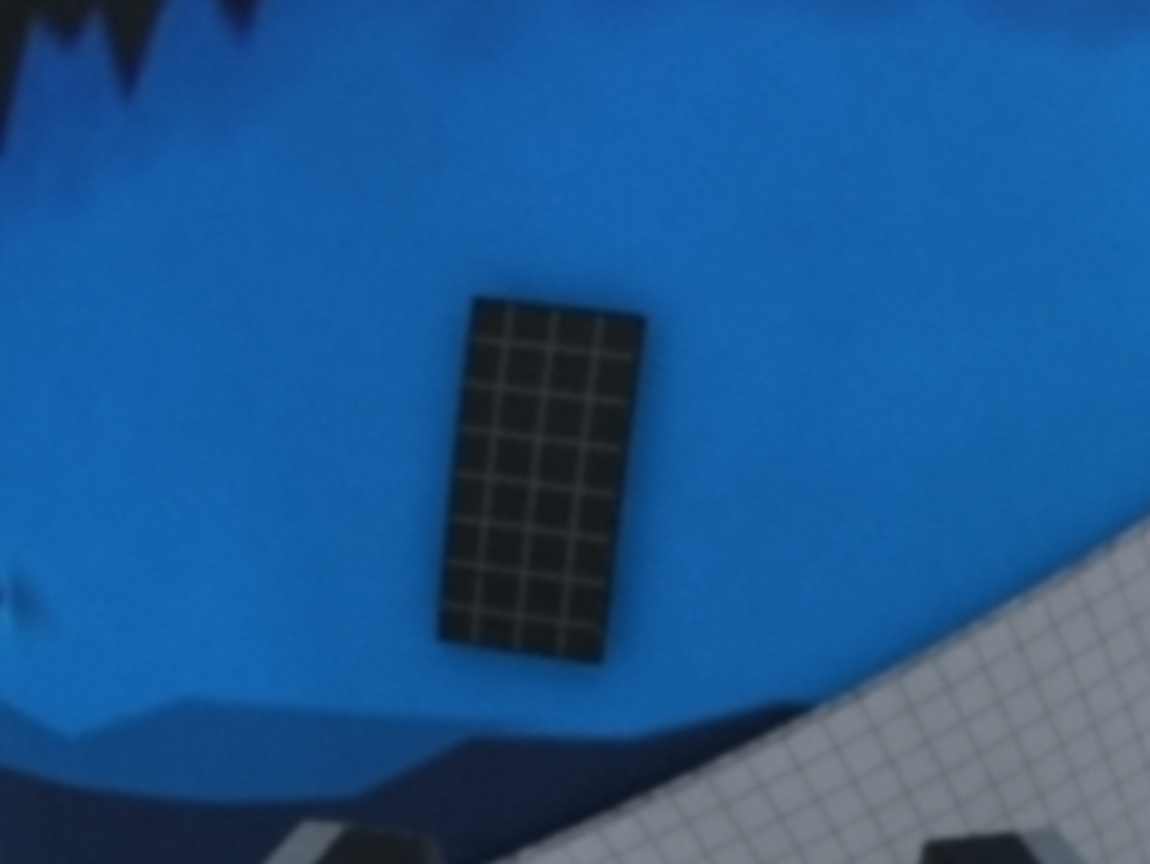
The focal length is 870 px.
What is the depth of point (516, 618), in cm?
15.3
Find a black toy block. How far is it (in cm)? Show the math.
Location: (549, 451)
Edge pixels: (516, 651), (560, 304)
Size in pixels = sqrt((560 - 516)^2 + (651 - 304)^2) = 350 px
Real size ≈ 6.2 cm
Depth = focal length * real size / size in pixels = 870 * 6.2 / 350 = 15.4 cm
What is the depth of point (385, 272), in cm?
15.1
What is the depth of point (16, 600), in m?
0.156
